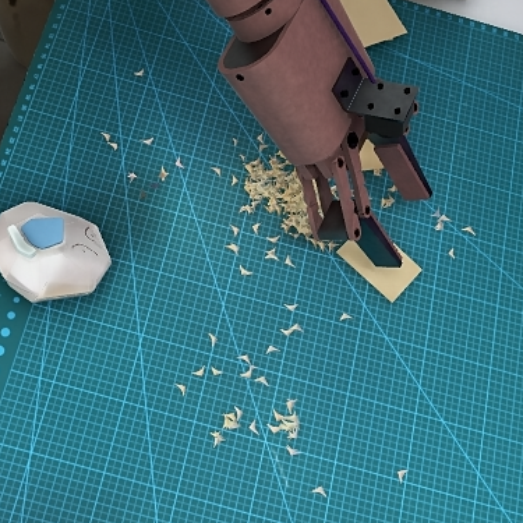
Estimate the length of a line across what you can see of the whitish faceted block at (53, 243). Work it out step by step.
Real size ≈ 6.8 cm
Endpoints: (34, 302), (64, 212)
Size in pixels = √((64 − 34)² + (302 − 212)²) = 95 px
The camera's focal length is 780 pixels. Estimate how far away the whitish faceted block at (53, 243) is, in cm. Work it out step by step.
Distance = focal length × real size ÷ size in pixels = 780 × 6.8 ÷ 95 = 55.8 cm
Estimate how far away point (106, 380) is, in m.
0.541
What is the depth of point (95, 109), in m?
0.608
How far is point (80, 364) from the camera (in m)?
0.542
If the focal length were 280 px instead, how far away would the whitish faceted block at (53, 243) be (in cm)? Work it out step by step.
Distance = focal length × real size ÷ size in pixels = 280 × 6.8 ÷ 95 = 20.0 cm
